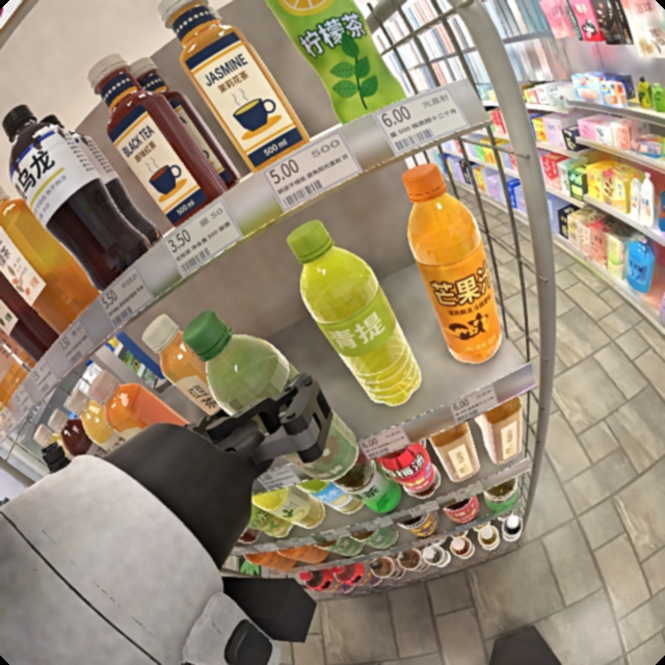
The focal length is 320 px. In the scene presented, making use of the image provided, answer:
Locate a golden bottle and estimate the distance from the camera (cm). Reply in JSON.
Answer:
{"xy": [244, 92], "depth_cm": 19.3}

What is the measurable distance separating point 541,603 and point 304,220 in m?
1.310

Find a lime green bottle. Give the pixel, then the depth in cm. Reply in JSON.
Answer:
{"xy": [384, 378], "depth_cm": 29.7}

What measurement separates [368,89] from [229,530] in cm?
29.4

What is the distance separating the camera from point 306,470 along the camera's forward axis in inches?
11.06

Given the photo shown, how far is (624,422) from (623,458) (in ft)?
0.524

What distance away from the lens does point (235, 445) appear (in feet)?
0.476

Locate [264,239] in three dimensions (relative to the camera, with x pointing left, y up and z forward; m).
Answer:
(0.101, 0.138, 0.454)

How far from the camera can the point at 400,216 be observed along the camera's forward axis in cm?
45.2

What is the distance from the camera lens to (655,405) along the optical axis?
2.663 ft

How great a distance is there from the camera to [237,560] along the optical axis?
4.178ft

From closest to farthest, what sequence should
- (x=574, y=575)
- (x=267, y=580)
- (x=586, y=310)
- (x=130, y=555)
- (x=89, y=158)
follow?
(x=130, y=555) → (x=267, y=580) → (x=89, y=158) → (x=574, y=575) → (x=586, y=310)

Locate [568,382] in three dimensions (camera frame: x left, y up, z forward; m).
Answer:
(-1.047, -0.223, 1.133)

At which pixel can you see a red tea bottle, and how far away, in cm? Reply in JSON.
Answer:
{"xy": [180, 186], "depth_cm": 24.3}

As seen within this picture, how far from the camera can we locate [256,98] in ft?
0.649

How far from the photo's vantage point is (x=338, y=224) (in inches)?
17.81

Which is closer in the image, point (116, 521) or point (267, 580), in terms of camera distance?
point (116, 521)

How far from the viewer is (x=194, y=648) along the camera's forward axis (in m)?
0.061

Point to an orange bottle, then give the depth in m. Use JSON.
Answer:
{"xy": [434, 250], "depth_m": 0.233}

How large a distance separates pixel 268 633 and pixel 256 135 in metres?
0.321

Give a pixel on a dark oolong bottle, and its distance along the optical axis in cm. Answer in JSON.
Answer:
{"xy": [65, 184], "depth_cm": 17.0}

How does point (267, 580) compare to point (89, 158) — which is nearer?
point (267, 580)
